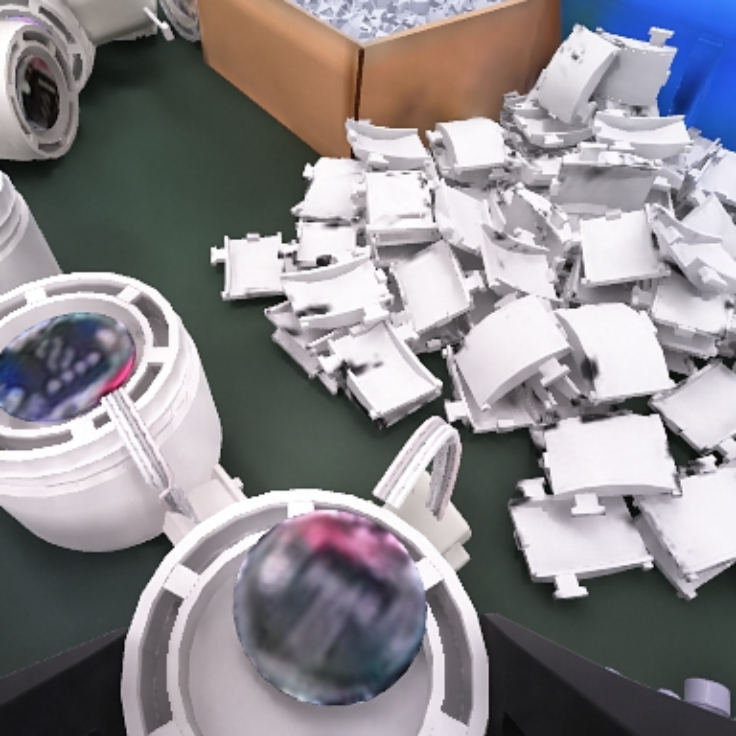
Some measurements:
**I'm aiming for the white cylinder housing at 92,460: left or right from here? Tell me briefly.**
Should be left.

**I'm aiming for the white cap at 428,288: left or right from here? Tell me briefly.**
Should be right.

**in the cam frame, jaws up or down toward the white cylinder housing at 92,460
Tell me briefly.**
Up, in its own frame.

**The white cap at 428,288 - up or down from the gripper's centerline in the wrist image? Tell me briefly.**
That's a move up.

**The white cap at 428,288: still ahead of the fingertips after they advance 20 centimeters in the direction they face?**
no

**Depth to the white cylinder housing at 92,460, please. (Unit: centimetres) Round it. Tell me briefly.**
It's roughly 12 centimeters from the lens.

